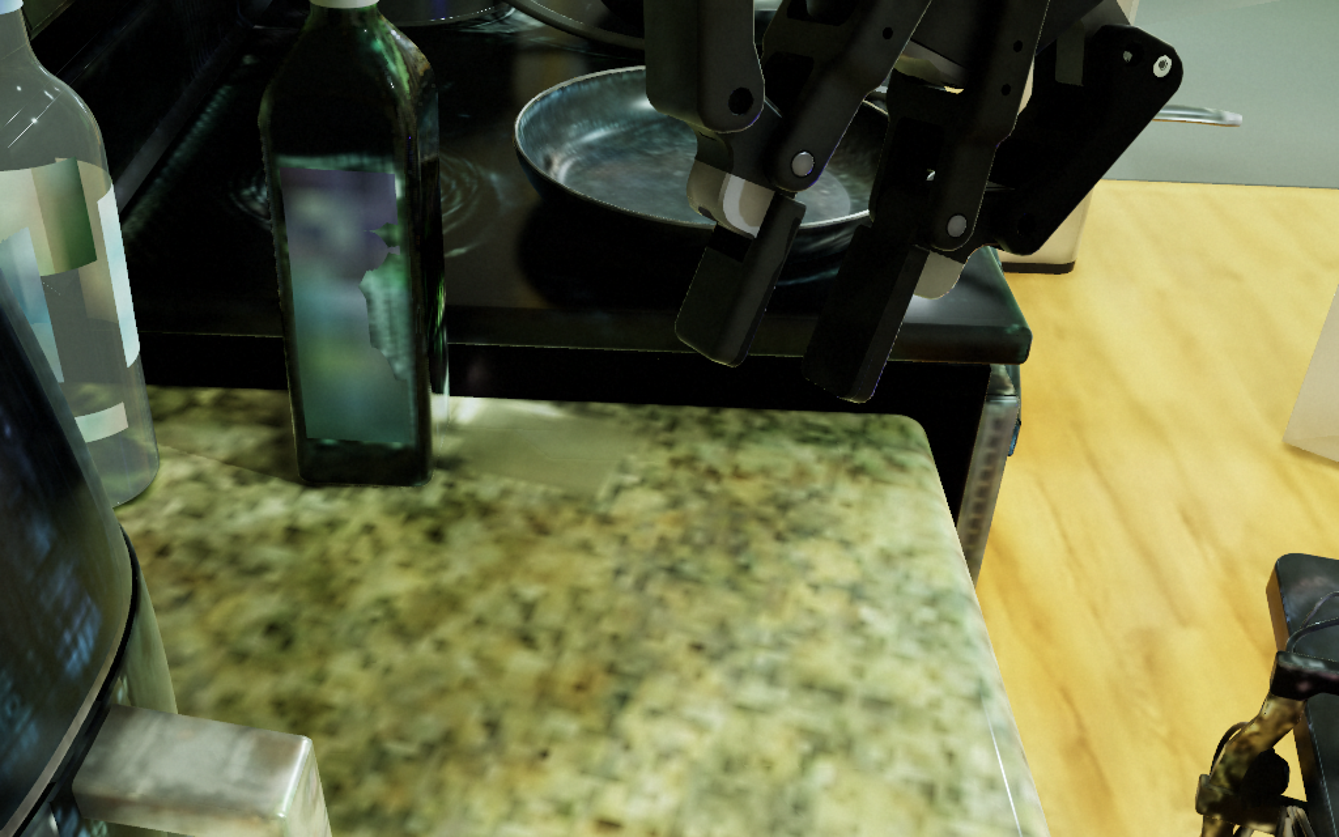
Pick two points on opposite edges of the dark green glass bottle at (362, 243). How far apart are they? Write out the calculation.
Physical span ≈ 9.0 cm
Edges: (273, 247), (443, 240)
Span in pixels = √((443 − 273)² + (247 − 240)²) = 170 px
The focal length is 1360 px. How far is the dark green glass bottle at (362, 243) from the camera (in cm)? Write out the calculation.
Distance = focal length × physical span ÷ span in pixels = 1360 × 9.0 ÷ 170 = 72.0 cm
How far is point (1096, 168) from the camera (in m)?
0.31
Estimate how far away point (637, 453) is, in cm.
78.3
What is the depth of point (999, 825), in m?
0.57
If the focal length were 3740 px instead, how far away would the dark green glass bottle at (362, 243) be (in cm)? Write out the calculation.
Distance = focal length × physical span ÷ span in pixels = 3740 × 9.0 ÷ 170 = 198.0 cm
